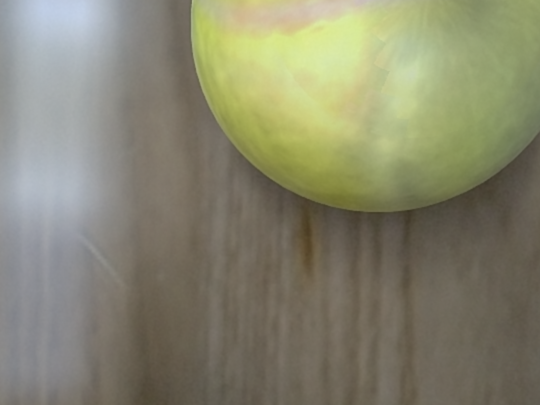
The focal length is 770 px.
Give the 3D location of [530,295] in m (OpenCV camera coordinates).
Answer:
(0.058, 0.021, 0.176)

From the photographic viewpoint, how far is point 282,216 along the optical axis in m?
0.172

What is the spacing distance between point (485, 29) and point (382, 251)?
0.075 m

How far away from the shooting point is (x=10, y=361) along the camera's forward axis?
0.170 metres

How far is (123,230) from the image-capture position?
170mm

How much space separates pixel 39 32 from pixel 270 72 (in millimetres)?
77

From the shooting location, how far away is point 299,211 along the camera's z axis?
0.172m

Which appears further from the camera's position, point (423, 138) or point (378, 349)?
point (378, 349)

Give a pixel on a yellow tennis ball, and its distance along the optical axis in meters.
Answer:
[359,110], 0.110 meters

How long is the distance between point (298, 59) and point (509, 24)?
0.097ft

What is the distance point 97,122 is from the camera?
16.9cm

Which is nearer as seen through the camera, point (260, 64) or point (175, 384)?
point (260, 64)

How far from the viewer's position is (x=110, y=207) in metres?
0.170

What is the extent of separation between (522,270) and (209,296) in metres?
0.070

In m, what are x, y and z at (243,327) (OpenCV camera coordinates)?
(-0.006, 0.028, 0.172)

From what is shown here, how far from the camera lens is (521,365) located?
6.94 inches

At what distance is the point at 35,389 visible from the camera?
17.0 centimetres
